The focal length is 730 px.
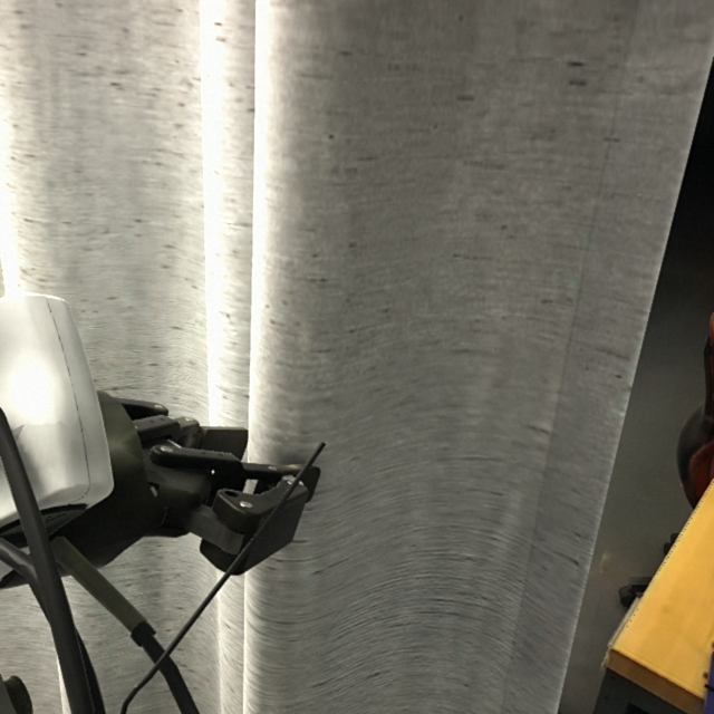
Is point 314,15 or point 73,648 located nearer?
point 73,648

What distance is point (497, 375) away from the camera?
0.413 meters

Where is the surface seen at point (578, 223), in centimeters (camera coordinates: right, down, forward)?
(11.3, -6.8, 37.1)

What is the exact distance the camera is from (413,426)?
0.418 m

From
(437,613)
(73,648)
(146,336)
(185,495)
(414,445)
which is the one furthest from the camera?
(146,336)

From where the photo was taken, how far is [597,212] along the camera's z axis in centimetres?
36.5

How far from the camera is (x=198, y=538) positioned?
72.3cm

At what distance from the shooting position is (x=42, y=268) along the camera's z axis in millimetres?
584

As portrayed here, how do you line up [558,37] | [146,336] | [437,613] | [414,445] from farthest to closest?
1. [146,336]
2. [437,613]
3. [414,445]
4. [558,37]

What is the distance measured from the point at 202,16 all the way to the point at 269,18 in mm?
150

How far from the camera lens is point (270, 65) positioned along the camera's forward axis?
31.4cm

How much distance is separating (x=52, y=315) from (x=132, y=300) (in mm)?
415

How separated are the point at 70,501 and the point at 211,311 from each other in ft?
1.058

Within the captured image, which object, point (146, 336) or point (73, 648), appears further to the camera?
point (146, 336)

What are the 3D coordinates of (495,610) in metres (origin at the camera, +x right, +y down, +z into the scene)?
(0.089, 0.162, 0.468)

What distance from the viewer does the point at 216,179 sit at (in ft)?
1.526

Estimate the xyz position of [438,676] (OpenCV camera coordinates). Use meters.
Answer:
(0.056, 0.219, 0.502)

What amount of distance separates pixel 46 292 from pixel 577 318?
0.425m

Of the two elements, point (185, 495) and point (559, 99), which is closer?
point (185, 495)

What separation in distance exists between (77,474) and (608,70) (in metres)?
0.294

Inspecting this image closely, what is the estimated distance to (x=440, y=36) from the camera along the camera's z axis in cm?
33.0

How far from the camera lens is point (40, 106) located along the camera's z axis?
52.8 cm

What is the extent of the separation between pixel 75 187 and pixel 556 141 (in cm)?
37.1
